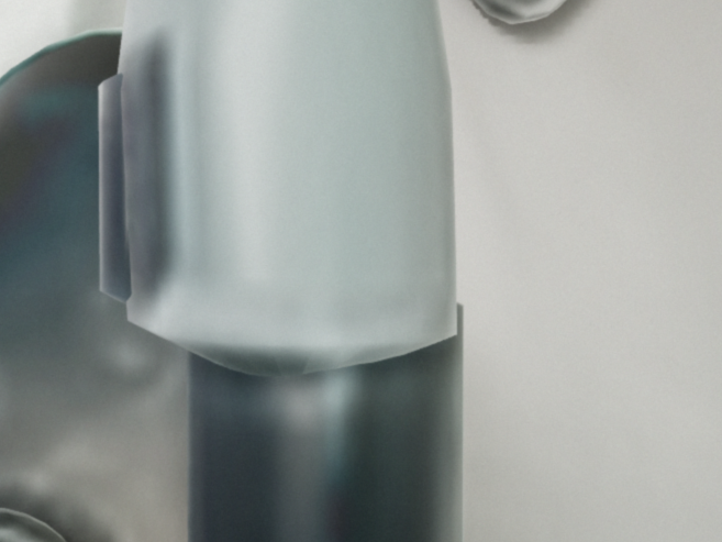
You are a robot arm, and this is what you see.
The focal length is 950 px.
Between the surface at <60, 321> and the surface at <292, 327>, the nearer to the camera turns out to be the surface at <292, 327>.
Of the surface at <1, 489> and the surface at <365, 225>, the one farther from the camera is the surface at <1, 489>.
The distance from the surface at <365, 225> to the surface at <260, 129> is one centimetre.
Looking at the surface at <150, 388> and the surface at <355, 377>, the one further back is the surface at <150, 388>.
